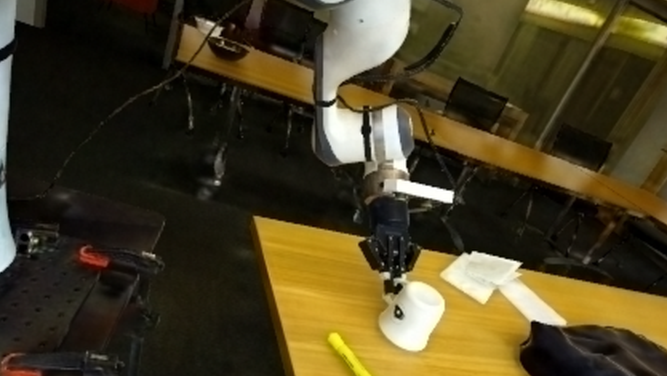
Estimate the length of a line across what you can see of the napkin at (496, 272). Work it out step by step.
Physical span ≈ 12.1 cm
Endpoints: (467, 265), (515, 277)
Span in the image = √((515 - 467)² + (277 - 265)²) = 49 px
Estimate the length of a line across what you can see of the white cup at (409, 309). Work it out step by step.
Physical span ≈ 11.2 cm
Endpoints: (393, 342), (422, 283)
Span in the image = √((422 - 393)² + (342 - 283)²) = 66 px
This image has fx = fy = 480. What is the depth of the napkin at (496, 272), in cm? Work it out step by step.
Distance from the camera = focal length × physical span / span in the image = 480 × 12.1 / 49 = 118.5 cm
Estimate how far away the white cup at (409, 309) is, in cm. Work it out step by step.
Distance from the camera = focal length × physical span / span in the image = 480 × 11.2 / 66 = 81.5 cm
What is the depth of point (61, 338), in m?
0.549
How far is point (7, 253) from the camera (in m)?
0.553
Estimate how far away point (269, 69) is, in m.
2.329
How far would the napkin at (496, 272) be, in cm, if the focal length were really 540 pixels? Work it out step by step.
Distance from the camera = focal length × physical span / span in the image = 540 × 12.1 / 49 = 133.3 cm
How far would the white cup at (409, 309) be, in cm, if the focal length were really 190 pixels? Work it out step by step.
Distance from the camera = focal length × physical span / span in the image = 190 × 11.2 / 66 = 32.2 cm
